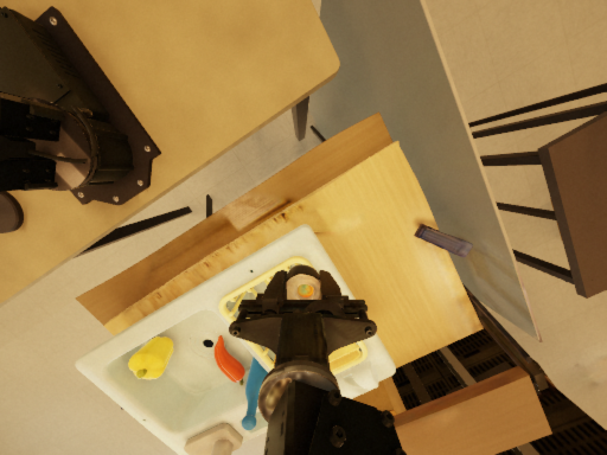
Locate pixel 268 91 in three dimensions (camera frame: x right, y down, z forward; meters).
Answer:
(-0.050, -0.193, 0.286)

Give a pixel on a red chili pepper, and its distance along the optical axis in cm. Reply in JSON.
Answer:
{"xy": [236, 373], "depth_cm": 33.2}

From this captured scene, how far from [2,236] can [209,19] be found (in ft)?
1.584

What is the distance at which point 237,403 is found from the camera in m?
0.314

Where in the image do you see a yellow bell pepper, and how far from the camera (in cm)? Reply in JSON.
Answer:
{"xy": [140, 363], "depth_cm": 29.8}

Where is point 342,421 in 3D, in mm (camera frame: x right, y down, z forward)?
(14, 71, 73)

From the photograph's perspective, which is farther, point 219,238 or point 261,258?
point 219,238

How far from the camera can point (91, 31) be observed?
265mm

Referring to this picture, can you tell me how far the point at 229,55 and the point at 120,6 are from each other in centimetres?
14.4

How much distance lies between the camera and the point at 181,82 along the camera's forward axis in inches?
11.07

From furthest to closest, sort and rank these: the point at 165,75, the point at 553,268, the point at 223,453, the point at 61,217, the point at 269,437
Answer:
1. the point at 553,268
2. the point at 61,217
3. the point at 223,453
4. the point at 165,75
5. the point at 269,437

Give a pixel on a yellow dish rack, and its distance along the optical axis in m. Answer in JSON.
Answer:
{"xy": [286, 266], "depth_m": 0.238}

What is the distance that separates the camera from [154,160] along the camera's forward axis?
0.308 m

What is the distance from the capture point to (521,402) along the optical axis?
0.318 meters

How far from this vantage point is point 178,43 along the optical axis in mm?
269

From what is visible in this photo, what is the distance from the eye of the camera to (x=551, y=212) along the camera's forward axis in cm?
73.7

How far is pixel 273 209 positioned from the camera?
324 millimetres

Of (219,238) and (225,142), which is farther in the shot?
(219,238)

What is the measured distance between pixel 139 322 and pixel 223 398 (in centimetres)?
19.4

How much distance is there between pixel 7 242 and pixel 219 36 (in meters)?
0.485
